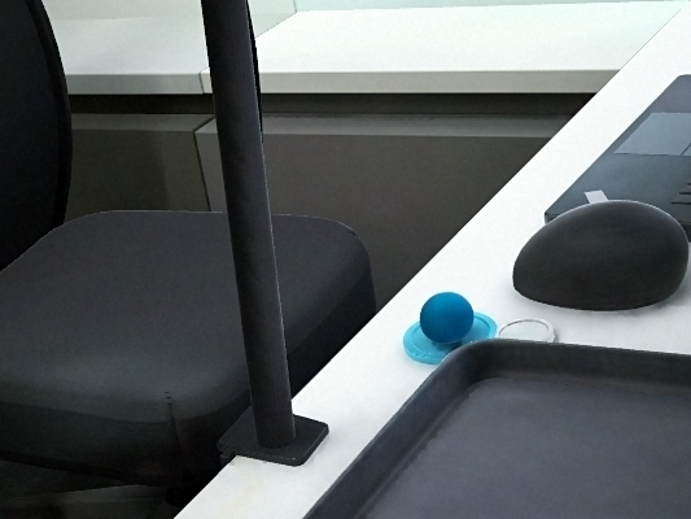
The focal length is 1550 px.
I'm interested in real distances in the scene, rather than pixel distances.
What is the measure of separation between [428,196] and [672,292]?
1085 mm

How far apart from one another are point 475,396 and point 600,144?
456 millimetres

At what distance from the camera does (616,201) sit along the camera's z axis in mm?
1102

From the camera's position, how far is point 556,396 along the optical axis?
969 millimetres

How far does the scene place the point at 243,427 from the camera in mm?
991

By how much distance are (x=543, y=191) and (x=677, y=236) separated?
0.762ft

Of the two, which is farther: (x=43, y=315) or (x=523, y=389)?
(x=43, y=315)

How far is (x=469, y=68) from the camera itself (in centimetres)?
209.6

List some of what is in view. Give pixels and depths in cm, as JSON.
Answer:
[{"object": "black computer mouse", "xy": [587, 239], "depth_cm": 106.7}]

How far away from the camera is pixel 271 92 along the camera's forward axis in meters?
2.252

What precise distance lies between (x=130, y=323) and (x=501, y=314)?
81.6cm

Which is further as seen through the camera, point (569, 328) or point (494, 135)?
point (494, 135)

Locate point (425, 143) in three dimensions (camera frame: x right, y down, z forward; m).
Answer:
(0.110, -0.159, 2.116)

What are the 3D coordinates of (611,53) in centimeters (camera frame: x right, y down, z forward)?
(35.3, -27.3, 205.3)

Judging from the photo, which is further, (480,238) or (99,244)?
(99,244)

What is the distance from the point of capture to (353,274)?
6.253 feet

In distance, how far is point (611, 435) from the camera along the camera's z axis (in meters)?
0.920

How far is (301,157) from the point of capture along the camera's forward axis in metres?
2.221
